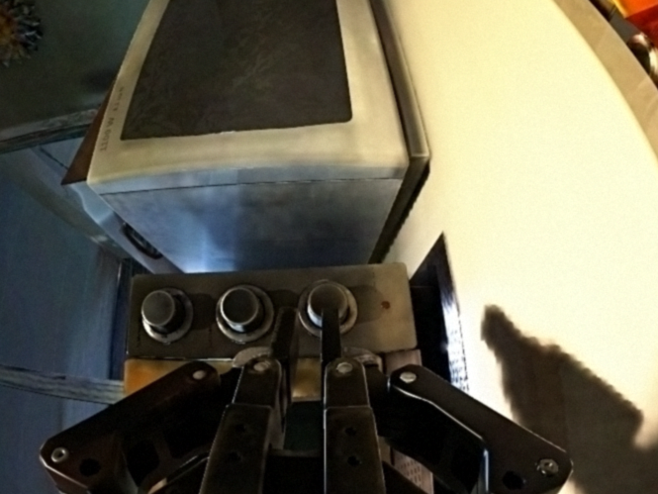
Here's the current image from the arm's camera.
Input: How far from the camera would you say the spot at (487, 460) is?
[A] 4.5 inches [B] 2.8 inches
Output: B
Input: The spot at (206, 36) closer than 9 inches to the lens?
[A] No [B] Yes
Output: A
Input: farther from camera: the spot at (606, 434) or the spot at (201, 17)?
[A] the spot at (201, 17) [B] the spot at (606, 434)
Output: A
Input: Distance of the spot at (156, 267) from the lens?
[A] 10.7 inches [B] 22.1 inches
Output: B
